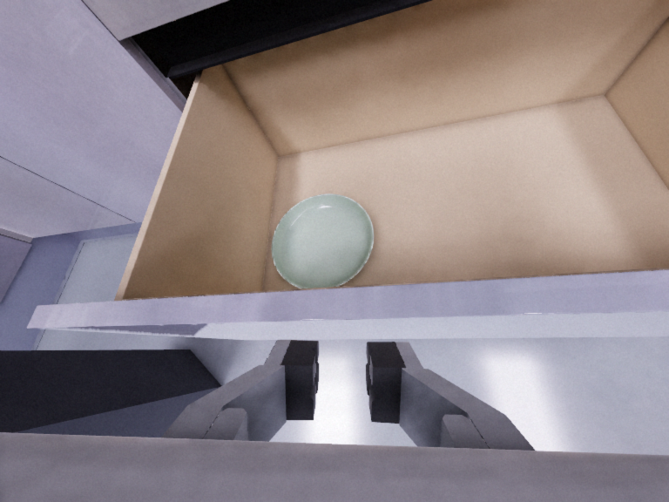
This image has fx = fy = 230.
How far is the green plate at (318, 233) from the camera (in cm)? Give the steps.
True size ≈ 19.9 cm
Edge pixels: (271, 240), (373, 240)
Apparent size = 373 − 271 = 102 px
Depth = focal length × true size / apparent size = 230 × 19.9 / 102 = 44.9 cm
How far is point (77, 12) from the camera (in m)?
0.245
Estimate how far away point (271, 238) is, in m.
0.493
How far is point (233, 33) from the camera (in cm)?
29.8
